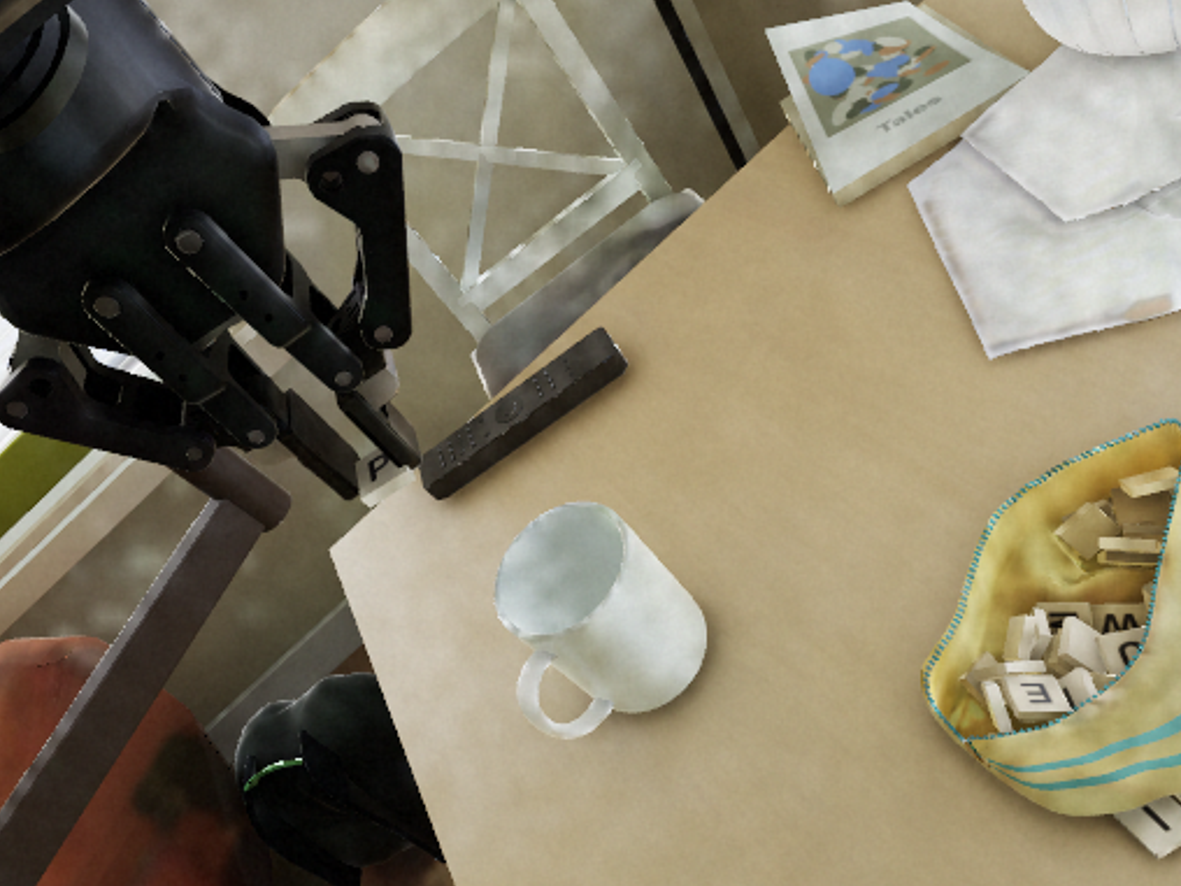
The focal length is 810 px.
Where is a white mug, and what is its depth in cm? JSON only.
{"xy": [552, 575], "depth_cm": 46.6}
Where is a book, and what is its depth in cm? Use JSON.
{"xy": [849, 91], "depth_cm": 62.9}
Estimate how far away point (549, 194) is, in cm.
148.6
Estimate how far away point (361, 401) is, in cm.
24.5
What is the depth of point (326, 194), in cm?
19.8
